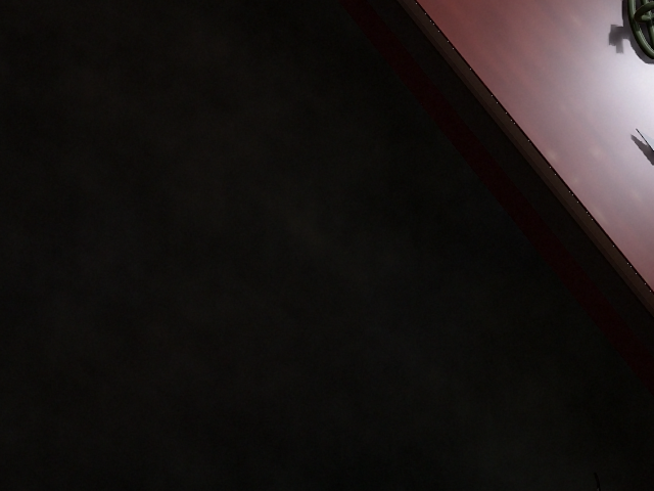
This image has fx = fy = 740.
What's the z-distance of pixel 652,15 from the camera? 0.260 meters
pixel 649,32 further than 0.1 meters from cam
(yes/no) Yes
How far off is pixel 634,15 from whoever took this picture? 0.257 meters
Can you estimate how far pixel 648,32 is from pixel 652,15? 0.006 meters
If I drew a straight line from pixel 635,19 to pixel 653,41, how long would it be? 0.010 meters
Estimate the camera's range to pixel 652,140. 0.253 meters
How far is pixel 634,15 located from pixel 649,32? 0.009 meters
What's the camera's distance to pixel 653,41? 0.259 meters
